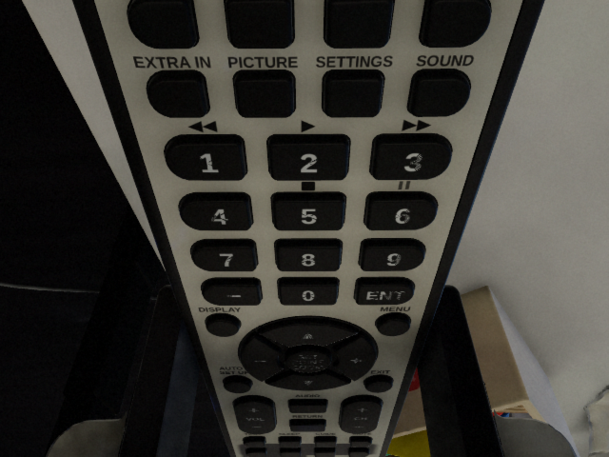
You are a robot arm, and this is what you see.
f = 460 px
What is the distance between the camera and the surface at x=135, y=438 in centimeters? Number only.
7.4
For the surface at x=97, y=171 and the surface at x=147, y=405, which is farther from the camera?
surface at x=97, y=171
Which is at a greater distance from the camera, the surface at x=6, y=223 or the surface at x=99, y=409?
surface at x=6, y=223
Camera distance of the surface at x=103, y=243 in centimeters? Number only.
130.5
